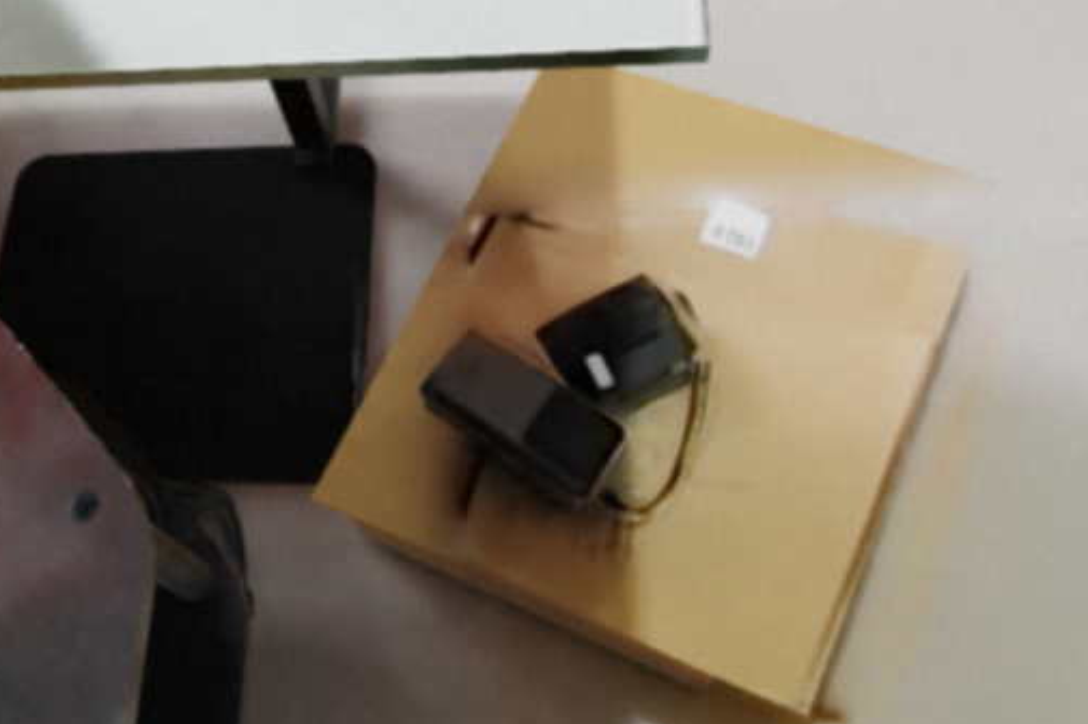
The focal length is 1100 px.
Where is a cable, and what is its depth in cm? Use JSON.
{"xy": [615, 498], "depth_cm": 71.6}
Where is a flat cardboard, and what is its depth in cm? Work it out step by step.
Position in the image: (765, 223)
Edge pixels: (443, 252), (902, 449)
Span in pixels = √((902 − 443)² + (449 − 252)²) = 499 px
Physical span ≈ 34.2 cm
Depth = focal length × physical span ÷ span in pixels = 1100 × 34.2 ÷ 499 = 75.4 cm
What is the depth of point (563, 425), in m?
0.713
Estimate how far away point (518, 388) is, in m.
0.728
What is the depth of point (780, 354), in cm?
75.4
